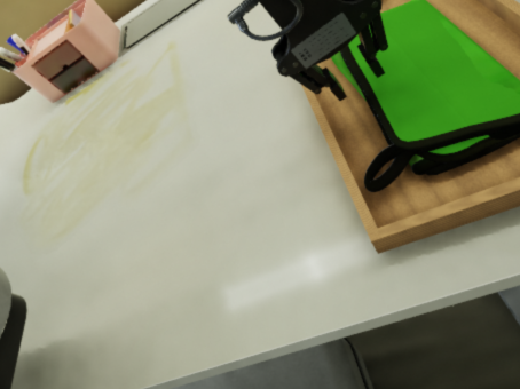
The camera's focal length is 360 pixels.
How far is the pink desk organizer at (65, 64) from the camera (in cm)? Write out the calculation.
True size ≈ 22.4 cm
Opposite edges: (27, 83), (111, 19)
Size in the image = √((111 - 27)² + (83 - 19)²) = 106 px
Depth = focal length · true size / size in the image = 360 · 22.4 / 106 = 76.1 cm
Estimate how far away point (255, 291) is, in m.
0.316
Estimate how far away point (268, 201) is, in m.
0.360
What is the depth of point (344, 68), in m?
0.383
